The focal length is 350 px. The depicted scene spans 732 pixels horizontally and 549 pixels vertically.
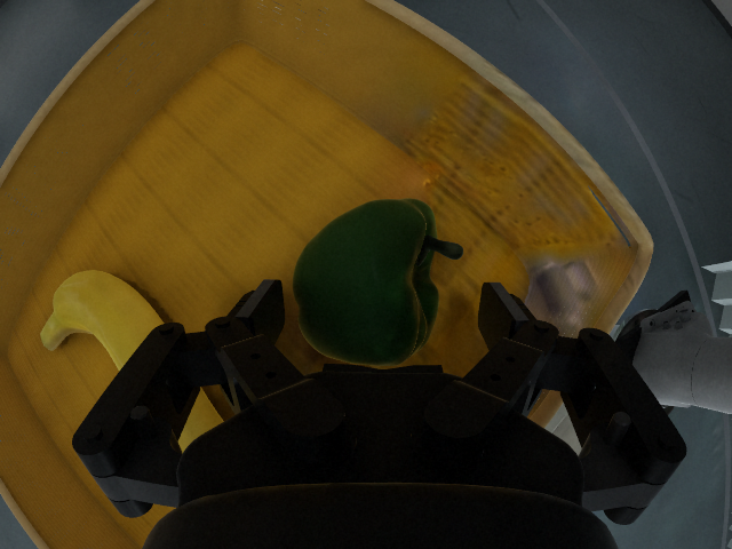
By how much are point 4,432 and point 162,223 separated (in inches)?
8.58

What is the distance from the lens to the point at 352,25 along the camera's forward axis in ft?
0.536

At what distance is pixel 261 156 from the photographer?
0.198m

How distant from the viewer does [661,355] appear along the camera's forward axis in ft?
1.388

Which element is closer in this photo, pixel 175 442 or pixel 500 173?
pixel 175 442

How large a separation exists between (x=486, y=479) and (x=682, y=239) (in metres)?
1.975

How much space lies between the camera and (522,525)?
0.024 metres

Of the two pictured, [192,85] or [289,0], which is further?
[192,85]

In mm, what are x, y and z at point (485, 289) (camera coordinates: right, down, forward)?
(49, 6, 140)

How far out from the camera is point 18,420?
16.6cm

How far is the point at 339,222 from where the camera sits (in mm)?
134

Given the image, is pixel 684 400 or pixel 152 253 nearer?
pixel 152 253

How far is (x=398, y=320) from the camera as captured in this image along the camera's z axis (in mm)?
120

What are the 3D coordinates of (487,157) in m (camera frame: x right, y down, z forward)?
(0.062, -0.060, 0.167)

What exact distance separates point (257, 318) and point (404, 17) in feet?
0.504

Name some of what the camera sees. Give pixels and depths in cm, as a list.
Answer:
- green bell pepper [364,275]: 12.2 cm
- yellow banana [114,312]: 15.3 cm

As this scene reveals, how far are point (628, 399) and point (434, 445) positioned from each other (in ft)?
0.174

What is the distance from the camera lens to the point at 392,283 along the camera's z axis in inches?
4.87
